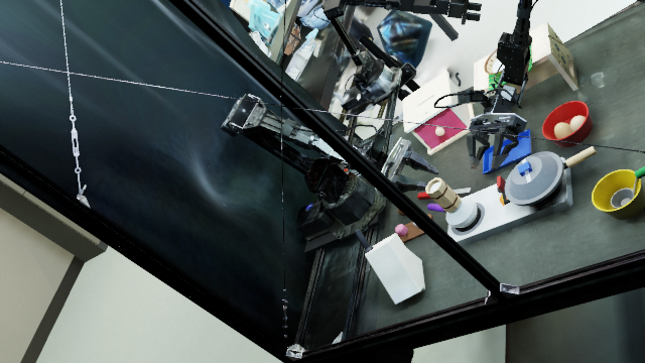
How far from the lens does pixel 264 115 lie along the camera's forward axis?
5.963 ft

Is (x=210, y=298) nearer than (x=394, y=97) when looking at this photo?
Yes

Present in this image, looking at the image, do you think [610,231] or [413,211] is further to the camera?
[610,231]

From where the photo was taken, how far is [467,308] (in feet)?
4.933

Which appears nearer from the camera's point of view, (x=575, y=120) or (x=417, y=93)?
(x=575, y=120)

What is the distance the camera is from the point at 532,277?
57.29 inches

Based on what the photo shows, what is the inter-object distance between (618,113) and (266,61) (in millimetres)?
1170

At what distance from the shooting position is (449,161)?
188.7 centimetres

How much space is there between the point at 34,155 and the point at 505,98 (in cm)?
100.5

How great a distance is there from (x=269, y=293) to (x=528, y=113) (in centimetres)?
79.0

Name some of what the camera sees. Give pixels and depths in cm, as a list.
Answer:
- wooden octagonal cylinder [452,202]: 160.5 cm
- lid [522,179]: 150.7 cm
- wooden structure [557,58]: 166.8 cm
- pan [577,156]: 147.8 cm
- white slotted block [406,281]: 163.4 cm

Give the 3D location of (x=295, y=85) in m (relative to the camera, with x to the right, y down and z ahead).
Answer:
(-0.089, -0.320, 2.408)

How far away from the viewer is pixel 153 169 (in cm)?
169.9

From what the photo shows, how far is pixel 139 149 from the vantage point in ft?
5.553

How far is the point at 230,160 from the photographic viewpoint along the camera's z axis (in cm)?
203.0

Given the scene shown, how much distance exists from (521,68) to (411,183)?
0.352 metres

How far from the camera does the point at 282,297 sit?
190.8 cm

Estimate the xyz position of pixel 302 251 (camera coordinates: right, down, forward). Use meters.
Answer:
(-0.057, 0.204, 2.112)
